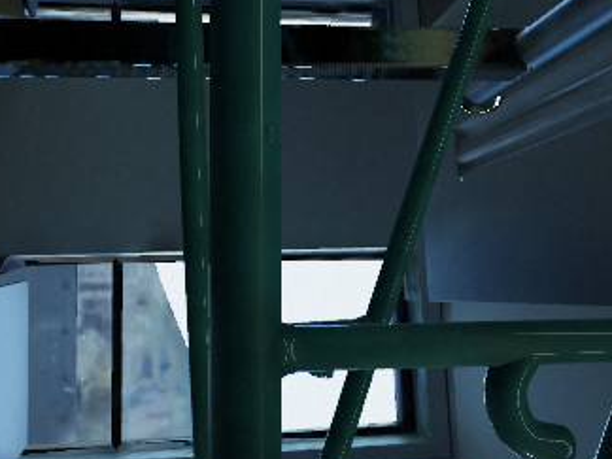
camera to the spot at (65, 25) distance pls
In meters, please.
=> Approximately 0.339 meters
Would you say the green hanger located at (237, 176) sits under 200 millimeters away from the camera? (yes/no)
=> Yes
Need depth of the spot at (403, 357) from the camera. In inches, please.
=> Approximately 3.3 inches
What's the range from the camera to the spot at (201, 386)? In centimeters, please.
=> Approximately 20.7 centimeters
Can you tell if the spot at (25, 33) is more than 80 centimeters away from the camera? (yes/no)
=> No
